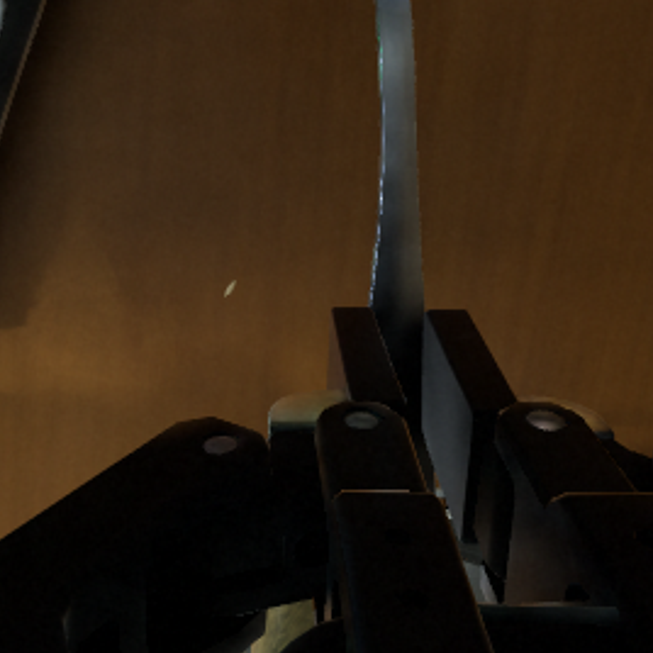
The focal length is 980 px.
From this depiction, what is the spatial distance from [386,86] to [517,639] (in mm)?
97

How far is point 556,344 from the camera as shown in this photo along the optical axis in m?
0.307

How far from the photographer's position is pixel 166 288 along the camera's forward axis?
0.955ft

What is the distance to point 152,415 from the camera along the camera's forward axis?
311 millimetres

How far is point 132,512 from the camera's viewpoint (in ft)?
0.349

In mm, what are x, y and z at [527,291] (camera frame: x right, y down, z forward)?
(59, -11, 298)

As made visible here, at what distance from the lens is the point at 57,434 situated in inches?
12.32

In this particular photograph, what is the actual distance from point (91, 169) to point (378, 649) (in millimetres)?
213

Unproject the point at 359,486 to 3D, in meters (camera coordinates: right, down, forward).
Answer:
(0.003, 0.017, 0.113)

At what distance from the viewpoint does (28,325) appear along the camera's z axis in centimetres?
29.4

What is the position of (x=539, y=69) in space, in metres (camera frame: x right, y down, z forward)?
(0.057, -0.071, 0.267)

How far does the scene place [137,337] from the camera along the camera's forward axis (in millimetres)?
298

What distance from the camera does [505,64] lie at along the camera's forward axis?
26.6cm

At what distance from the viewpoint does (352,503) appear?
0.103 m
